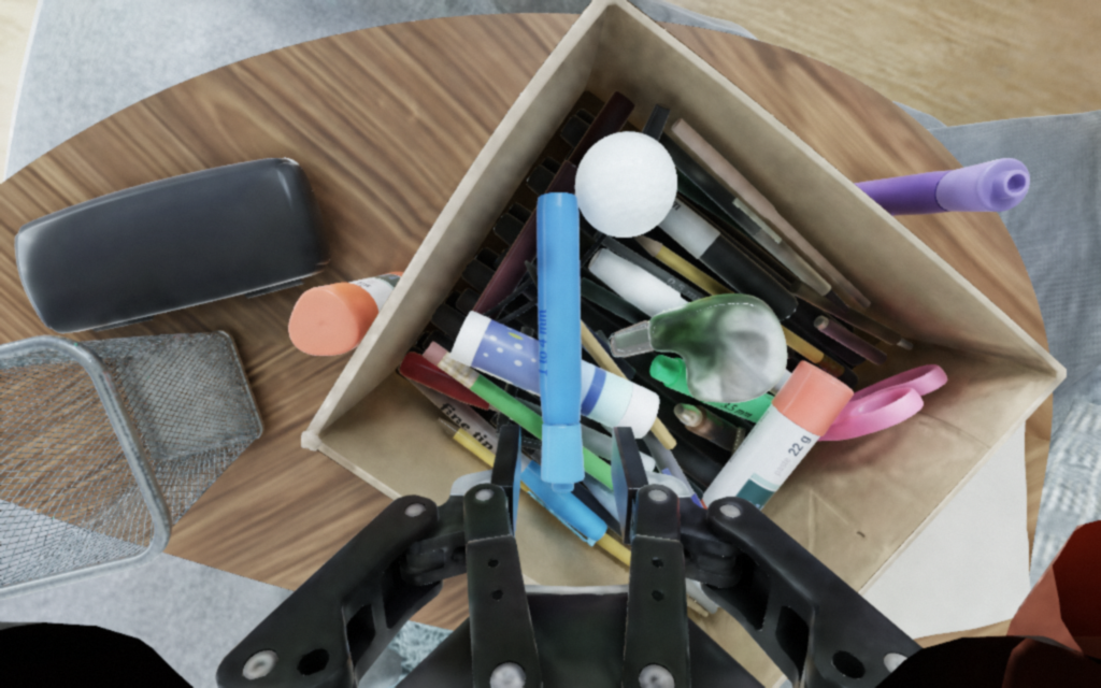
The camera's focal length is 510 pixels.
need width of the black case
I need it in cm. 6.4 centimetres or so.
Compute the real length of the black case. I need it in cm. It's about 15.7 centimetres long.
narrower than 2.7 centimetres, the white golf ball near (624, 188)? (yes/no) no
From this vantage point, how far off is the blue glue stick near (510, 358) in cm? Somewhere near 21.7 centimetres.
